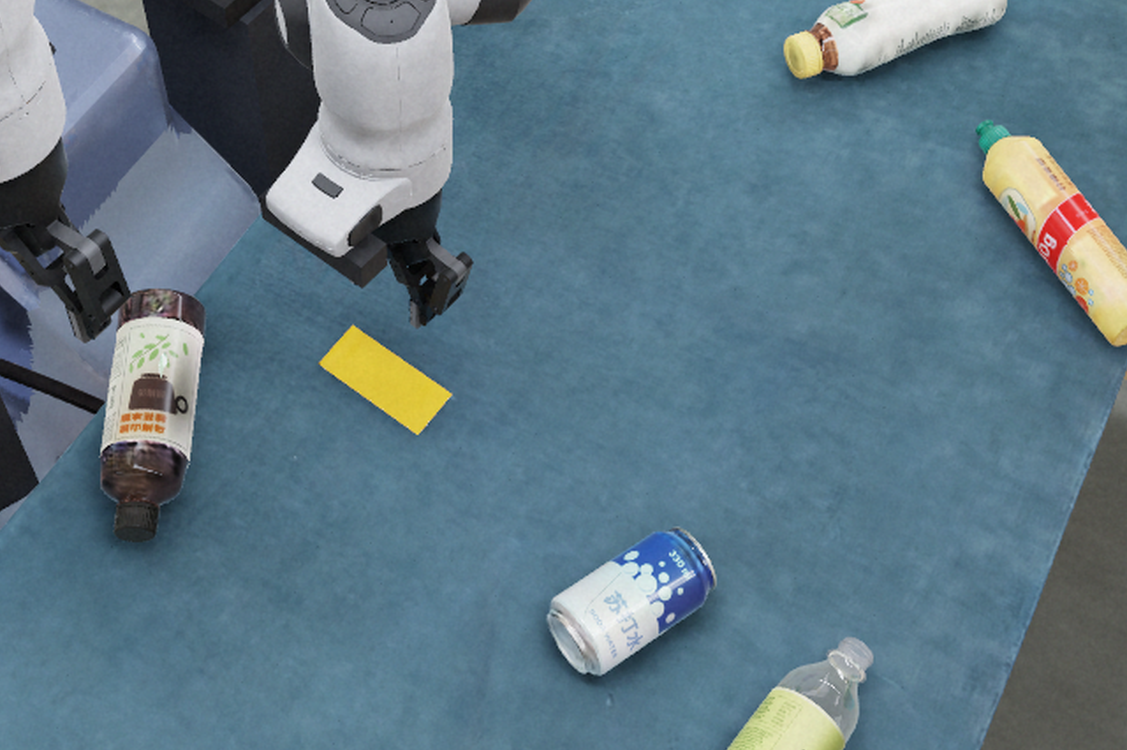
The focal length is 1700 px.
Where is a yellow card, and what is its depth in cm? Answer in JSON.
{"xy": [383, 377], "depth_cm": 136.1}
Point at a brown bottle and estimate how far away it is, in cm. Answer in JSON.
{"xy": [171, 330], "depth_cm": 130.1}
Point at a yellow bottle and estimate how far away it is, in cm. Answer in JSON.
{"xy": [1112, 287], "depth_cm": 141.5}
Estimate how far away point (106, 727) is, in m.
1.184
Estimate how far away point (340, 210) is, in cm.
110.1
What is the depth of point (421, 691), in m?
1.220
